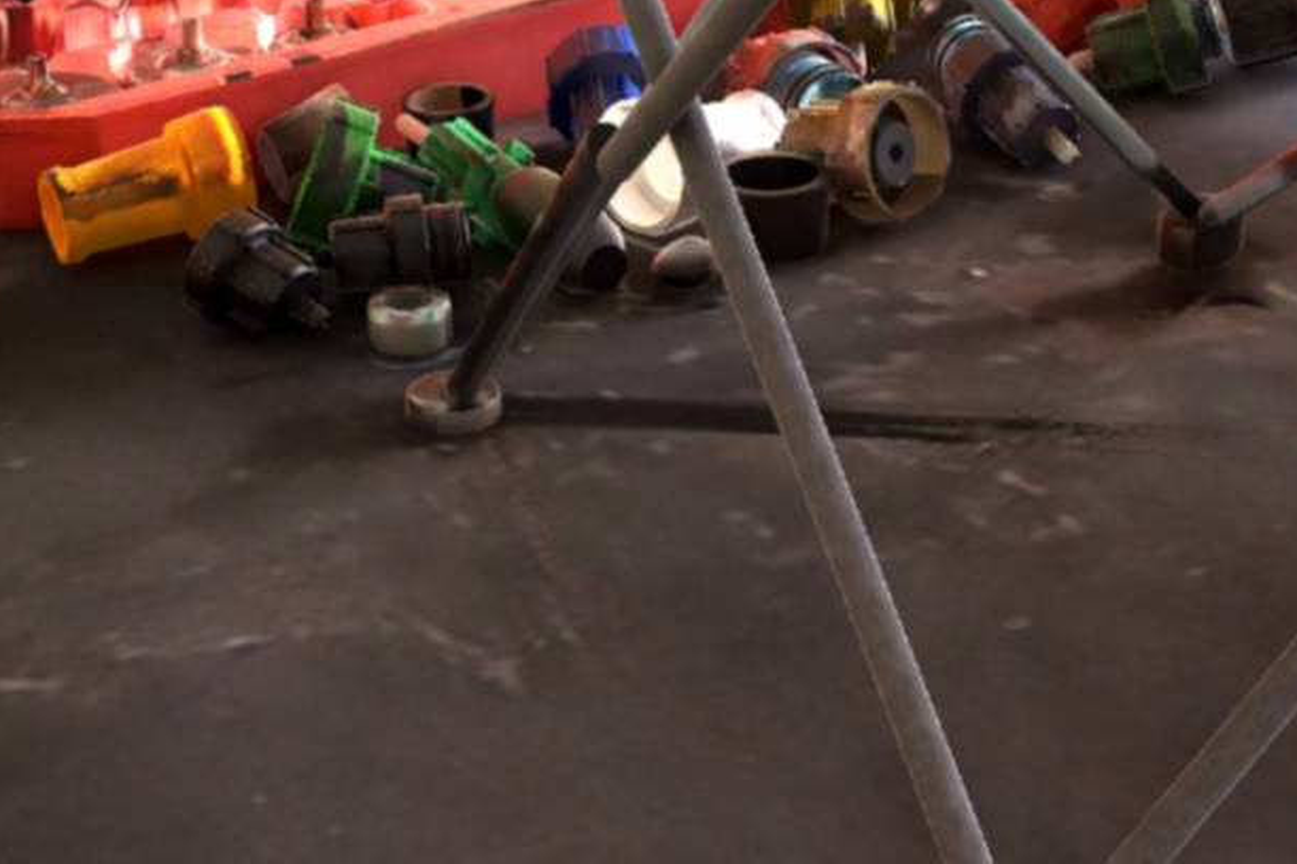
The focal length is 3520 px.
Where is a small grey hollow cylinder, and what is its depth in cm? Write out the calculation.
Location: (410, 321)
Edge pixels: (367, 319), (452, 319)
Apparent span = 452 - 367 = 85 px
Actual span ≈ 3.1 cm
Depth = focal length × actual span / apparent span = 3520 × 3.1 / 85 = 128.4 cm
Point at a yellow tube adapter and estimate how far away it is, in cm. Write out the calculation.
Location: (179, 181)
Edge pixels: (49, 233), (248, 155)
Apparent span = √((248 - 49)² + (233 - 155)²) = 214 px
Actual span ≈ 8.8 cm
Depth = focal length × actual span / apparent span = 3520 × 8.8 / 214 = 144.7 cm
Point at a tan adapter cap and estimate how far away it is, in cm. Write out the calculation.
Location: (862, 128)
Edge pixels: (829, 99), (933, 200)
Apparent span = √((933 - 829)² + (200 - 99)²) = 145 px
Actual span ≈ 6.0 cm
Depth = focal length × actual span / apparent span = 3520 × 6.0 / 145 = 145.7 cm
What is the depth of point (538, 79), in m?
1.539
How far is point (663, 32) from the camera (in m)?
1.031
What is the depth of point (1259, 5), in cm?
154.1
